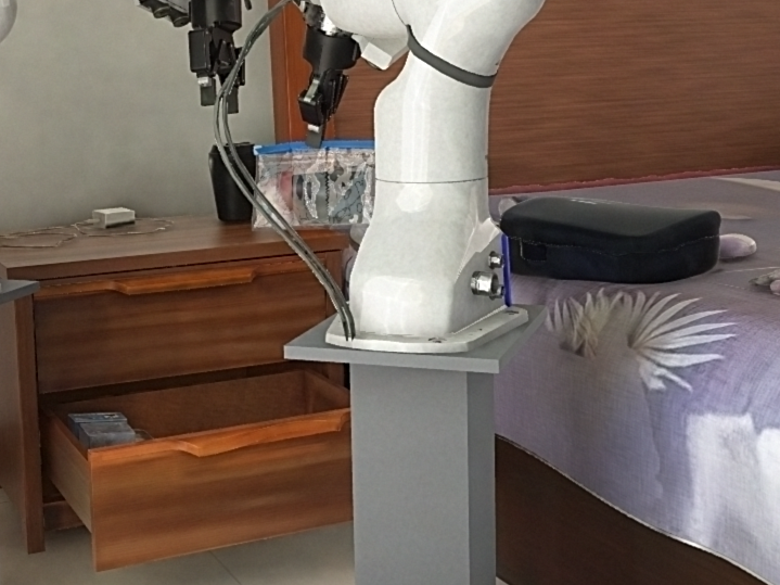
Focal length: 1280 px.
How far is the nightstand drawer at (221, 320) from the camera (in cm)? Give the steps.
Physical size ≈ 46.1 cm
Endpoints: (34, 340), (325, 310)
Size in pixels = sqrt((325 - 34)^2 + (340 - 310)^2) = 293 px
Depth = focal length * physical size / size in pixels = 1280 * 46.1 / 293 = 201.4 cm
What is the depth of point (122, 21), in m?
2.24
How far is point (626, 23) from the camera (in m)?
2.50
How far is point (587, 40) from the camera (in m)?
2.47
